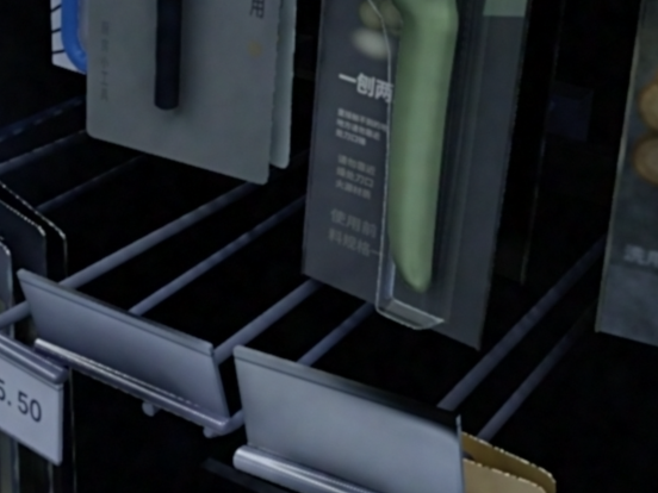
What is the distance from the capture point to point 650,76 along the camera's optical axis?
0.495 meters

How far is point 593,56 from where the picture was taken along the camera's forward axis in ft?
2.755

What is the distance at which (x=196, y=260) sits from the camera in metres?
0.997

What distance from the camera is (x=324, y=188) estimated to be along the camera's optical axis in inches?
21.93

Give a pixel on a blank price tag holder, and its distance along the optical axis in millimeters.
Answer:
[371,455], 453 millimeters

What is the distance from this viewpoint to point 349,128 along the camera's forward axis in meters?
0.538

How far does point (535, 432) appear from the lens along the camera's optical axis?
3.169ft

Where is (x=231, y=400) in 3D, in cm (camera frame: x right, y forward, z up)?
(-7.8, 110.1, -12.2)

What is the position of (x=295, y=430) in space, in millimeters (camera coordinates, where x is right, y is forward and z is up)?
(-12, 469, -62)

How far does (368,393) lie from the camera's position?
0.439 meters

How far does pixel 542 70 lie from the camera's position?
53.3 centimetres

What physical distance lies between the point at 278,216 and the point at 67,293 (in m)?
0.256

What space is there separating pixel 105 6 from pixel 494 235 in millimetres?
195

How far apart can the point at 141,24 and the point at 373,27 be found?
115mm
